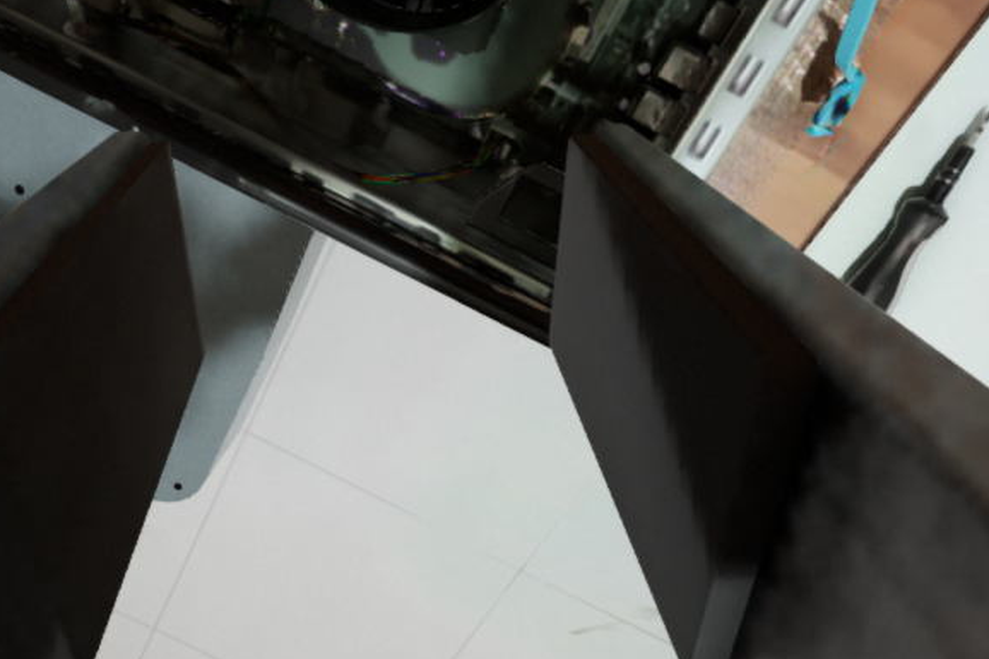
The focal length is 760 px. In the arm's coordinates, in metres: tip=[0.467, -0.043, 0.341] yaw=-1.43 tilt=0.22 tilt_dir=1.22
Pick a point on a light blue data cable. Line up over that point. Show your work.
Light blue data cable: at (859, 12)
Spot straight below the gripper: (490, 73)
Gap right in the picture ≈ 0.128 m
Gap up in the picture ≈ 0.024 m
Picture right, in the arm's axes = (cos(yaw), sin(yaw)) = (cos(-1.43), sin(-1.43)) = (0.140, -0.990)
Picture up, in the arm's axes = (-sin(yaw), cos(yaw)) = (0.990, 0.140)
Move = gap right × picture right + gap up × picture up = 0.128 × (0.140, -0.990) + 0.024 × (0.990, 0.140) = (0.042, -0.123) m
Target = tip + move = (0.467, -0.043) + (0.042, -0.123) = (0.509, -0.166) m
Length of the move = √(0.042² + (-0.123)²) = 0.130 m
Already lined up (within 0.02 m)? 0.130 ≥ 0.02, so no
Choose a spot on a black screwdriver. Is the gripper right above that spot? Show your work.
Black screwdriver: at (897, 261)
Spot straight below the gripper: (490, 73)
Gap right in the picture ≈ 0.179 m
Gap up in the picture ≈ -0.075 m
Picture right, in the arm's axes = (cos(yaw), sin(yaw)) = (cos(-1.43), sin(-1.43)) = (0.140, -0.990)
Picture up, in the arm's axes = (-sin(yaw), cos(yaw)) = (0.990, 0.140)
Move = gap right × picture right + gap up × picture up = 0.179 × (0.140, -0.990) + (-0.075) × (0.990, 0.140) = (-0.049, -0.188) m
Target = tip + move = (0.467, -0.043) + (-0.049, -0.188) = (0.418, -0.231) m
Length of the move = √((-0.049)² + (-0.188)²) = 0.194 m
Lined up (within 0.02 m)? 0.194 ≥ 0.02, so no
